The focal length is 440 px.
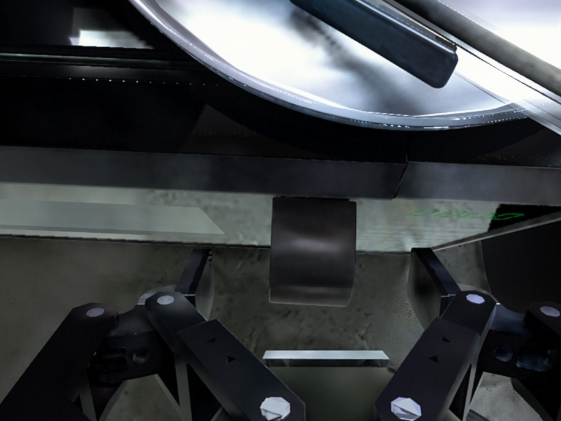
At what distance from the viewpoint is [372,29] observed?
0.382 ft

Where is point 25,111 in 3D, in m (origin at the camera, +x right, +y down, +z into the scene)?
(-0.078, -0.030, 0.135)

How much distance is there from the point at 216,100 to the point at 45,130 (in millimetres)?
53

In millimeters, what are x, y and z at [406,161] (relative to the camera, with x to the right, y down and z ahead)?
(38, -15, 134)

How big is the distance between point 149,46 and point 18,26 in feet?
0.139

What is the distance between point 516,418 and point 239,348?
0.385 meters

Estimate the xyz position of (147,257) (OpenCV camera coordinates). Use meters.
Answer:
(-0.122, 0.043, 0.405)

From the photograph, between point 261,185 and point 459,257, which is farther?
point 459,257

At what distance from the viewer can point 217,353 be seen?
0.102m

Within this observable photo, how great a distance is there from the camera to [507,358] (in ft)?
0.419

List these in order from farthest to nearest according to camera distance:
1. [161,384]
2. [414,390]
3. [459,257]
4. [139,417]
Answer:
[459,257] > [139,417] > [161,384] > [414,390]

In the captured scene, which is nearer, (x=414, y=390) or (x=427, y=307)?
(x=414, y=390)

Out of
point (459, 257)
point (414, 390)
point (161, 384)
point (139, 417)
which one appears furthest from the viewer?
point (459, 257)

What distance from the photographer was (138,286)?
1.313 ft

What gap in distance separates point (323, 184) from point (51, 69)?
93 millimetres

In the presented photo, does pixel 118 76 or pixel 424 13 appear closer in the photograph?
pixel 424 13

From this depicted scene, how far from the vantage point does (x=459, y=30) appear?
0.349ft

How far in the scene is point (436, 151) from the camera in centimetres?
13.6

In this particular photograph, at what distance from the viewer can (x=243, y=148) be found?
0.134 m

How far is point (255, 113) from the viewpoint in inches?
5.35

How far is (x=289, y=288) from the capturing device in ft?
0.521

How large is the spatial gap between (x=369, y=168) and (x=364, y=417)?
0.239 ft
